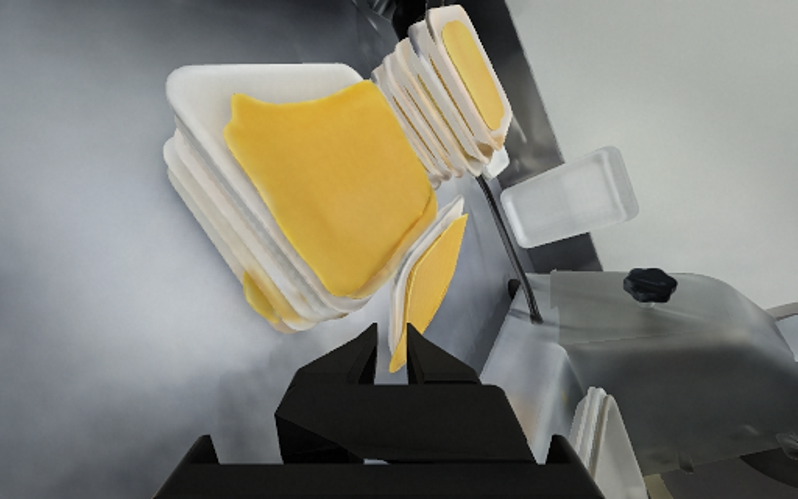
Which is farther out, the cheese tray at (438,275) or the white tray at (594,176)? The white tray is more distant.
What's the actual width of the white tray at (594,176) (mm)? Around 139 millimetres across.
